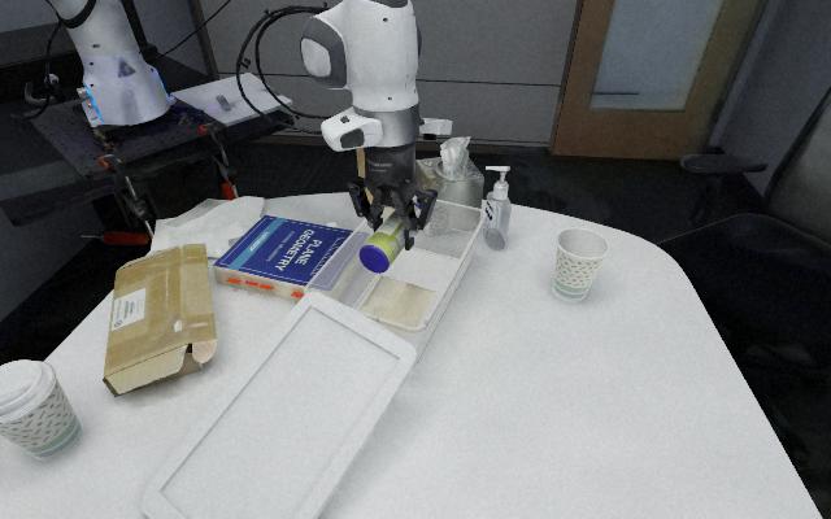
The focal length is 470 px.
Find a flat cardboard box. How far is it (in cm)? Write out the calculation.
Position in the image: (140, 337)
Edges: (109, 325), (214, 312)
Size in the image = √((214 − 109)² + (325 − 312)²) = 106 px
True size ≈ 16.6 cm
Depth = focal length × true size ÷ size in the image = 470 × 16.6 ÷ 106 = 73.6 cm
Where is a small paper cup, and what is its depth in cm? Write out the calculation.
Position in the image: (579, 249)
Edges: (555, 294), (590, 229)
Size in the image = √((590 − 555)² + (294 − 229)²) = 74 px
True size ≈ 13.1 cm
Depth = focal length × true size ÷ size in the image = 470 × 13.1 ÷ 74 = 83.2 cm
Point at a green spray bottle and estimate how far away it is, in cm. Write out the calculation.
Position in the image: (391, 241)
Edges: (374, 233), (398, 254)
Size in the image = √((398 − 374)² + (254 − 233)²) = 32 px
True size ≈ 4.9 cm
Depth = focal length × true size ÷ size in the image = 470 × 4.9 ÷ 32 = 72.0 cm
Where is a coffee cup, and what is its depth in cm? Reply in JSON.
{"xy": [43, 432], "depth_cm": 58.0}
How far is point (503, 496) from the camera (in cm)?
58.0
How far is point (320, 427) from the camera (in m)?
0.58
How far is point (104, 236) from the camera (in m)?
1.06
